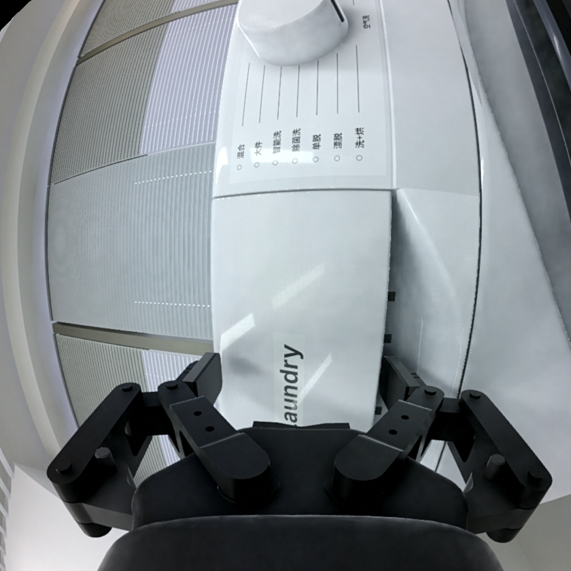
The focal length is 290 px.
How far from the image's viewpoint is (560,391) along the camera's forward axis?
0.10m

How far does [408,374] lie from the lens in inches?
4.46

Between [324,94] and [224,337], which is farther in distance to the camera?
[224,337]

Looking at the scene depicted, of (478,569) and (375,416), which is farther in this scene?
(375,416)

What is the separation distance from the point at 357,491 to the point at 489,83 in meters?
0.19

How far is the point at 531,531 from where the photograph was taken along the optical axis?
1.429 feet

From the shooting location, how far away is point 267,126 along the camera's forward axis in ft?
0.42

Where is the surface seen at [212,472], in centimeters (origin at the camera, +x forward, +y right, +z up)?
(5.5, -1.8, -4.3)

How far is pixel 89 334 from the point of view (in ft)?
5.01

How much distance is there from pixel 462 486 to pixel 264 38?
0.863 ft

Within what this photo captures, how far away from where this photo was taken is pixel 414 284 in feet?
0.43

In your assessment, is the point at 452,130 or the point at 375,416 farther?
the point at 375,416

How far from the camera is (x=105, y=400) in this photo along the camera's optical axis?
0.277 ft

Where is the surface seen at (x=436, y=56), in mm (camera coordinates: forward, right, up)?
(95, 71, 116)

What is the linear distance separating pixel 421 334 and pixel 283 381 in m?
0.08

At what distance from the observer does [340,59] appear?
0.11 meters

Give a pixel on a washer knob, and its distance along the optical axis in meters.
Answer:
(307, 18), 0.088 meters

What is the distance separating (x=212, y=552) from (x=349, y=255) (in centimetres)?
11.6
